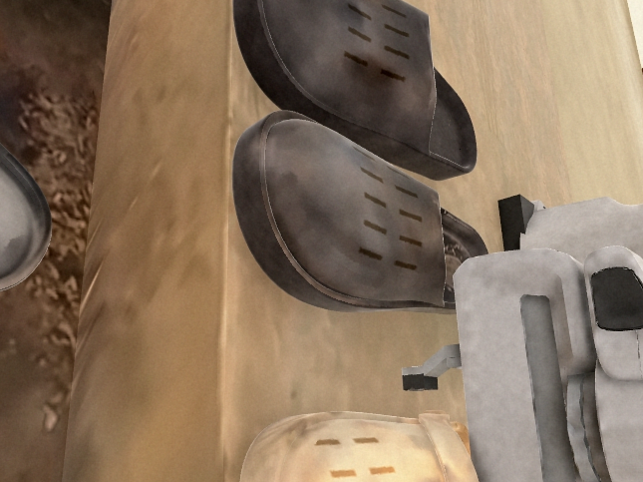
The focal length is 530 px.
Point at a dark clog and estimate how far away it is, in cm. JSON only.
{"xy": [353, 219], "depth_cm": 30.4}
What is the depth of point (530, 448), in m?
0.279
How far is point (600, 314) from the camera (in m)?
0.254
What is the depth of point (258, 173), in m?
0.282
